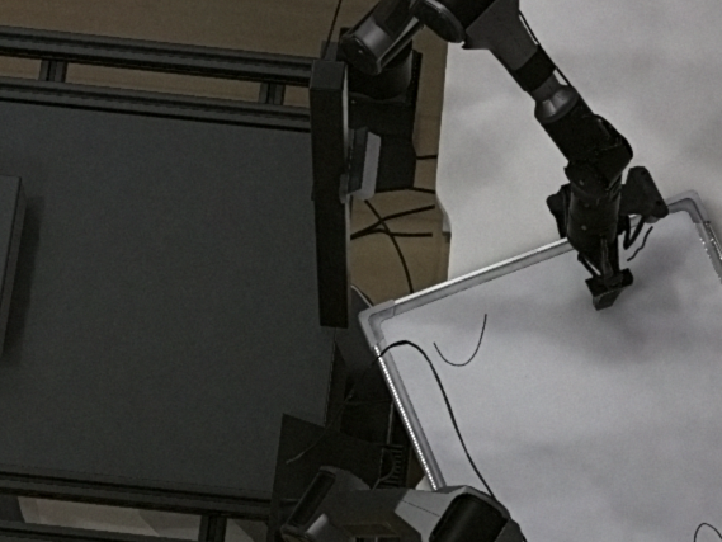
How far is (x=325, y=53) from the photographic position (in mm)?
4017

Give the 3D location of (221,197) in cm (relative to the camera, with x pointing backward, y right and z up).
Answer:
(-401.5, -17.3, 9.1)

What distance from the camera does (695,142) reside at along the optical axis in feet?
13.149

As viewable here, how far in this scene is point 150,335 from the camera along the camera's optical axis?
394.4 cm

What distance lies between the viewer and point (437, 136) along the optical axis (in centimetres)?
486.1

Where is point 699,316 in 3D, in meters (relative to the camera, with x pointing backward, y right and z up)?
(-3.896, 0.410, -0.055)

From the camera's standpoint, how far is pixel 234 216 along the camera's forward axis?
4.005 meters

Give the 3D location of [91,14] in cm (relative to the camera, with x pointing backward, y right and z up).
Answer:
(-494.2, -40.9, 39.0)

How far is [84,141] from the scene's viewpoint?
4045mm

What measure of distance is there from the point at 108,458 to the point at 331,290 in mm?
341

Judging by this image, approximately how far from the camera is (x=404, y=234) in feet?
15.727

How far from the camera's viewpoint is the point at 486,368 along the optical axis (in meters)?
3.873

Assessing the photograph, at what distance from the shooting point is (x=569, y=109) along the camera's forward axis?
3.666 metres
